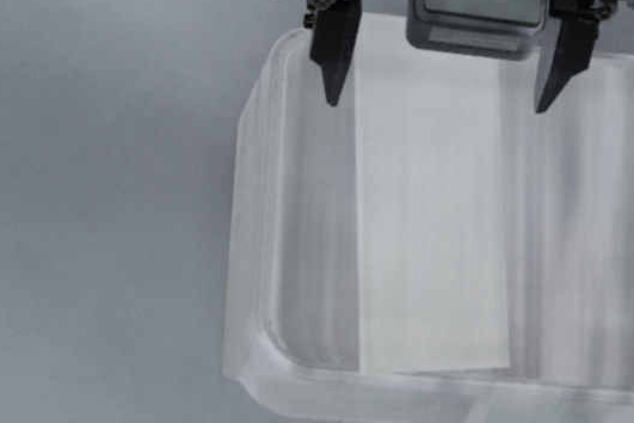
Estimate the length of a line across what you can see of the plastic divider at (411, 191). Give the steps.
Physical size ≈ 5.4 cm
Opposite edges: (355, 193), (503, 188)
Size in pixels = √((503 − 355)² + (193 − 188)²) = 148 px
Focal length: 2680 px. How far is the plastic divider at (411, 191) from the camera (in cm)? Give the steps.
Distance from the camera = focal length × physical size ÷ size in pixels = 2680 × 5.4 ÷ 148 = 97.8 cm
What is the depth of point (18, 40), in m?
1.067
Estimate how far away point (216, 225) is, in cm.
105.2
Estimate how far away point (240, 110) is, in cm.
106.9
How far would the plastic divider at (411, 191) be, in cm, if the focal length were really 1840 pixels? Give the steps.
Distance from the camera = focal length × physical size ÷ size in pixels = 1840 × 5.4 ÷ 148 = 67.1 cm
